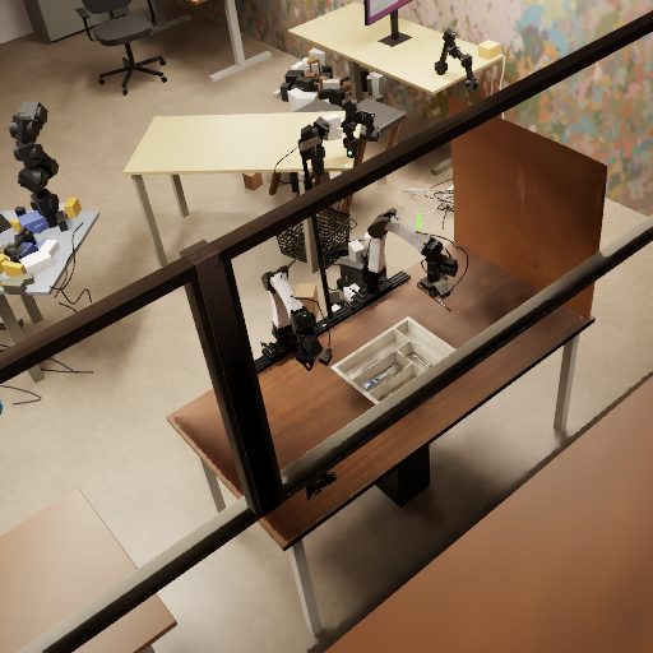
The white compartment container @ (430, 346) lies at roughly 3.41 meters from the camera.
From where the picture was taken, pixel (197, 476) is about 3.97 meters away.
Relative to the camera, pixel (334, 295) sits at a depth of 4.82 meters.
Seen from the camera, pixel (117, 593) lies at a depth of 2.27 meters.
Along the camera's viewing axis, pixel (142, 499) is 3.90 meters out.
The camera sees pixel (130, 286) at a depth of 1.76 meters.
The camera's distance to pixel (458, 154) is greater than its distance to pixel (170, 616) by 0.93 meters.
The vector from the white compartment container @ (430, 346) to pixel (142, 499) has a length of 1.59 meters.
